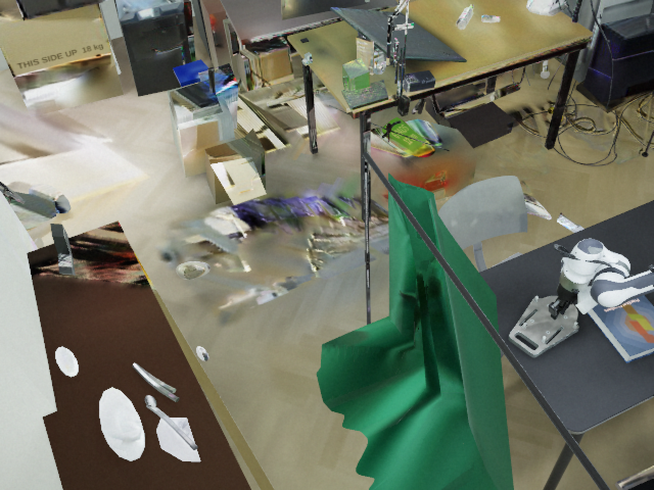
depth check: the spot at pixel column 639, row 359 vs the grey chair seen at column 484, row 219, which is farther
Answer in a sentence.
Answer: Between the grey chair seen at column 484, row 219 and the spot at pixel column 639, row 359, the one that lies farther from the camera is the grey chair seen at column 484, row 219.
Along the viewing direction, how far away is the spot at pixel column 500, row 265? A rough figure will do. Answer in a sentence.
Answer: The camera is separated from the spot at pixel column 500, row 265 by 2.5 m.
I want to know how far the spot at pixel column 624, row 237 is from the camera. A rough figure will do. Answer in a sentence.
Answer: The camera sees the spot at pixel column 624, row 237 at a depth of 2.5 m.
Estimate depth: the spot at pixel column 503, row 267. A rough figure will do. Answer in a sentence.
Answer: From where the picture was taken, the spot at pixel column 503, row 267 is about 2.5 m away.
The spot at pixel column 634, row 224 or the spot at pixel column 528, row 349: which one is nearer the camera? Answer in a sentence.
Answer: Of the two, the spot at pixel column 634, row 224 and the spot at pixel column 528, row 349, the one nearest the camera is the spot at pixel column 528, row 349.
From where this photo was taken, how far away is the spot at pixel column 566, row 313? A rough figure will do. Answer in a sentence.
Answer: The range from the camera to the spot at pixel column 566, row 313 is 2.3 m.
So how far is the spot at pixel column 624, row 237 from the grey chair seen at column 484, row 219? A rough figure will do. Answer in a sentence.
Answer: As the crow flies, the spot at pixel column 624, row 237 to the grey chair seen at column 484, row 219 is 0.6 m.
